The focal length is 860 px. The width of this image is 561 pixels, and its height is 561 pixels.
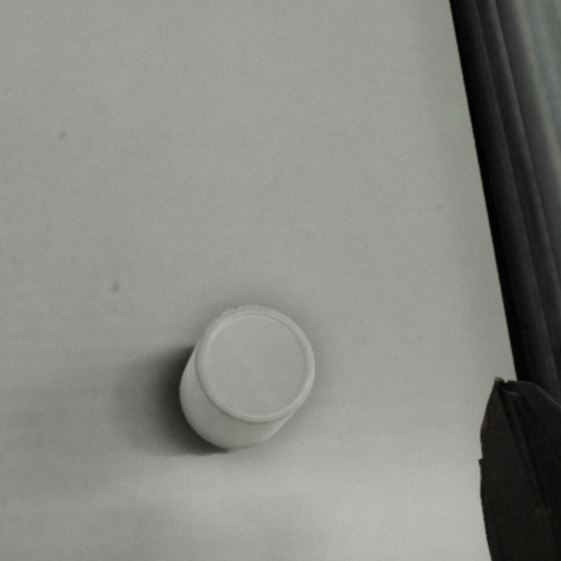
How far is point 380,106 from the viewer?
0.18 meters

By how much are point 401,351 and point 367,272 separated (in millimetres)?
17

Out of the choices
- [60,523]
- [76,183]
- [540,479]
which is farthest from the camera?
[76,183]

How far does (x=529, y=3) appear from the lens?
0.18 metres

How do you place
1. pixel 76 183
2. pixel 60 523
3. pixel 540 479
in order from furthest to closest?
pixel 76 183, pixel 60 523, pixel 540 479

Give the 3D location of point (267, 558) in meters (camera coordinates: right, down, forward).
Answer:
(-0.002, 0.046, 0.146)

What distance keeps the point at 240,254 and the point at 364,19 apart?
65 mm

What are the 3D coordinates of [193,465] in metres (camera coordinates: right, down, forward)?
(-0.015, 0.032, 0.149)

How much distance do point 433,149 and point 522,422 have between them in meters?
0.10

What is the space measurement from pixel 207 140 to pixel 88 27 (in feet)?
0.12

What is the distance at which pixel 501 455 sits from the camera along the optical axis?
0.318 ft

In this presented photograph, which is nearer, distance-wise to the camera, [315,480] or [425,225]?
[315,480]

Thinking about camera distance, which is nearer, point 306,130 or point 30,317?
point 30,317

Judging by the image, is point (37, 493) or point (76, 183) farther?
point (76, 183)

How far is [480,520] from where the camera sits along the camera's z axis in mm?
156

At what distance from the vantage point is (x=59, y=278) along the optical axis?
6.10 inches

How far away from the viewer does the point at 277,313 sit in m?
0.14

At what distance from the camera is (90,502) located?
14.3cm

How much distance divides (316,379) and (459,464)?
0.03 metres

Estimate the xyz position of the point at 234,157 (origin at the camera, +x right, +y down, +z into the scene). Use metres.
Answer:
(-0.009, -0.025, 0.171)

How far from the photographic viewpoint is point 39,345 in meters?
0.15

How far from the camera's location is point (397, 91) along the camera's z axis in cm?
18.5
